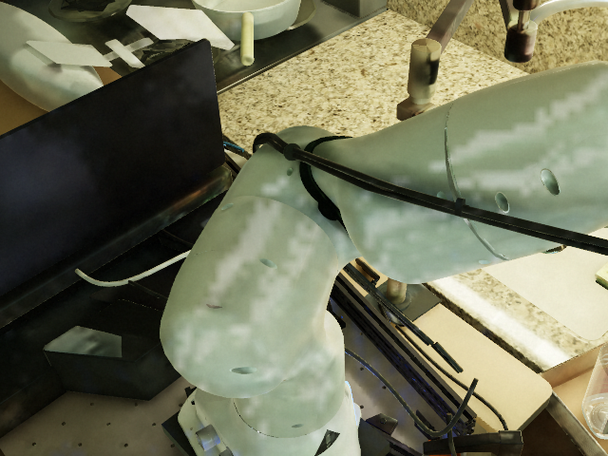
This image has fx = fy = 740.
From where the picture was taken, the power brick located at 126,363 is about 88 cm away.
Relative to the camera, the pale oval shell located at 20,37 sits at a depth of 144 cm.
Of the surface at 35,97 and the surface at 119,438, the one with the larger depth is the surface at 35,97.
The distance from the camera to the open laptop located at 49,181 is 86 cm.
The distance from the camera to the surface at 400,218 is 46 cm.
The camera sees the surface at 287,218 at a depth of 54 cm.
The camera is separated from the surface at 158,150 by 96 cm.
